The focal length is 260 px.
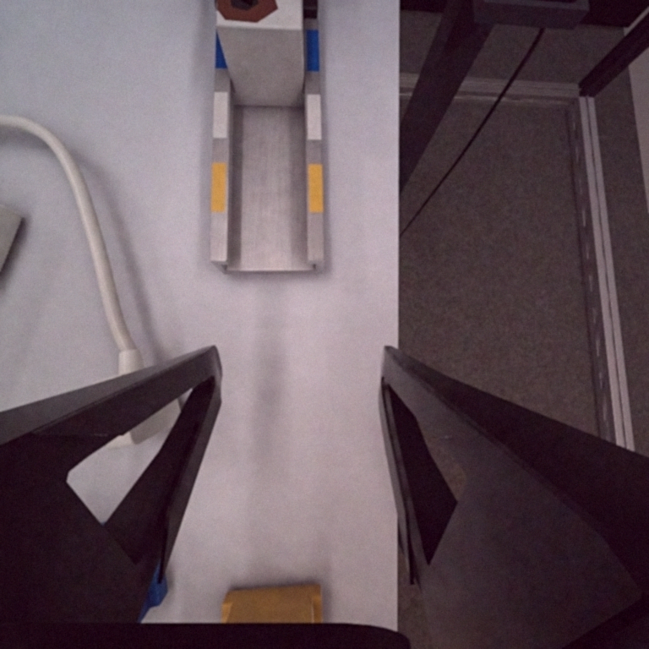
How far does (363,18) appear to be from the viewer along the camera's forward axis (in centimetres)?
20.0

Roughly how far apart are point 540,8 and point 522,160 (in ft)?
2.96

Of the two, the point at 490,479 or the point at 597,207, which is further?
the point at 597,207

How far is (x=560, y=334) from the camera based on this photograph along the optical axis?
812 millimetres

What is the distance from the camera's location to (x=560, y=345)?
808mm

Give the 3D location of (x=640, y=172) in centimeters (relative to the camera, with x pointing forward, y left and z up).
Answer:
(89.3, -107.6, 51.6)

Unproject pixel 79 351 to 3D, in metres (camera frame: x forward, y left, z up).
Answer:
(0.162, 0.152, -0.017)

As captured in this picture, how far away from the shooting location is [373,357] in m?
0.17

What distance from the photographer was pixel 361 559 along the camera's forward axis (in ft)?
0.51

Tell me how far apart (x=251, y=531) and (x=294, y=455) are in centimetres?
4.9

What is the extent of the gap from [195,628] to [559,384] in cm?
107.0

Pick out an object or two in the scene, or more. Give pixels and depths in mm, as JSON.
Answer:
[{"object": "rail", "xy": [269, 141], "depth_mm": 175}, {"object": "white power cord", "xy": [111, 306], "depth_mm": 143}]

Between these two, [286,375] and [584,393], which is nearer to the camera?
[286,375]

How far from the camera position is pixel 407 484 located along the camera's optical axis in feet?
0.24

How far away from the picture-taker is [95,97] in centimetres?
18.3

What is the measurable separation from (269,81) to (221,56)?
3.3 centimetres

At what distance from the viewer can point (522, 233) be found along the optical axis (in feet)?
2.77
